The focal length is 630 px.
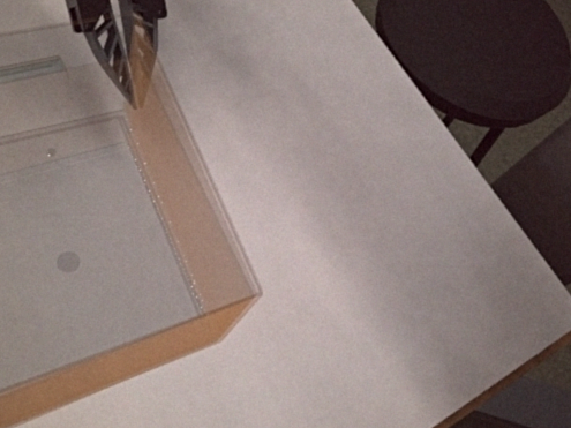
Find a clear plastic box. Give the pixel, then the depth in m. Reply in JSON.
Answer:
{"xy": [91, 201], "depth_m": 0.319}

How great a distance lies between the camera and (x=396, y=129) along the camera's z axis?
0.552 m

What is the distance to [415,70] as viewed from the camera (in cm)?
92.9

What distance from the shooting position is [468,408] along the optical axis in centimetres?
47.6

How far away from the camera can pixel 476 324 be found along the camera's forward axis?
48.7 cm

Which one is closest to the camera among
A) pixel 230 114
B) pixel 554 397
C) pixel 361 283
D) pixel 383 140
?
pixel 361 283

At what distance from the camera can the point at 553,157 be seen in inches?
21.92

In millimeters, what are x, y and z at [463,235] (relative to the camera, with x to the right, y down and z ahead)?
(145, 18, 521)

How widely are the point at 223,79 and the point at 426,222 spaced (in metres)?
0.205

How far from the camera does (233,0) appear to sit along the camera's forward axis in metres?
0.566

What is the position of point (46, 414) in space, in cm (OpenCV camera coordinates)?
(-14.4, 12.1, 37.3)

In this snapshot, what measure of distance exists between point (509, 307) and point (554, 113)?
130.4 centimetres

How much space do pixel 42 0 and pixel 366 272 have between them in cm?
34.3

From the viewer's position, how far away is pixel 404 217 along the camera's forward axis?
1.681 ft

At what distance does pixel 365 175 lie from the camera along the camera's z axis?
0.520 meters

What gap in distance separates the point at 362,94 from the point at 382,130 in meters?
0.040

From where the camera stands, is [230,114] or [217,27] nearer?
[230,114]

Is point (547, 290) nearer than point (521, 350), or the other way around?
point (521, 350)
